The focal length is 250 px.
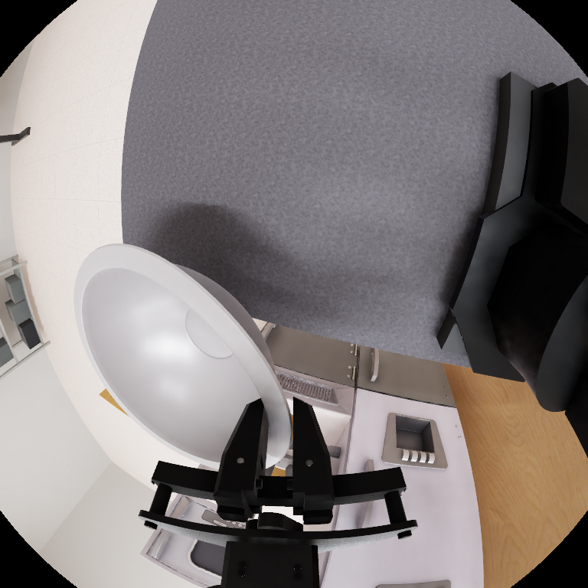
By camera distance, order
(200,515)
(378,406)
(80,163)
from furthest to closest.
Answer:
(80,163)
(378,406)
(200,515)

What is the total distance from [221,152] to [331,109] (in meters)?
0.09

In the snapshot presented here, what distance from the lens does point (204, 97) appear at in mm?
148

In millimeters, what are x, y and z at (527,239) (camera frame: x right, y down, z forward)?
(148, -35, 108)

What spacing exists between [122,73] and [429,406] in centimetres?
169.3

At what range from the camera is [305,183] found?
160mm

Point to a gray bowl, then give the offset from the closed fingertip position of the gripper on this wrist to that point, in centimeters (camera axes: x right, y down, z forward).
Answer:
(165, 319), offset (-9.7, -3.9, 6.9)

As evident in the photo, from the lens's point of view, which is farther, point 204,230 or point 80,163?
point 80,163

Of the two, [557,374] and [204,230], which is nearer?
[557,374]

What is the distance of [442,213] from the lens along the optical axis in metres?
0.14

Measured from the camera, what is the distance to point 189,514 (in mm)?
285

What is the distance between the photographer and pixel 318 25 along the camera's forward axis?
106mm

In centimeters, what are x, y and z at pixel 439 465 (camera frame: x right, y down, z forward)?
(25.5, 30.1, 31.8)

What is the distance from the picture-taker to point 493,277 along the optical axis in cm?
12.8

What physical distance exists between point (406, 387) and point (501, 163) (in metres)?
0.51

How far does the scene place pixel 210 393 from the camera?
0.628 ft

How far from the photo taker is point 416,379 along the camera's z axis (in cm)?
53.6

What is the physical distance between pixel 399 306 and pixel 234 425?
0.502ft
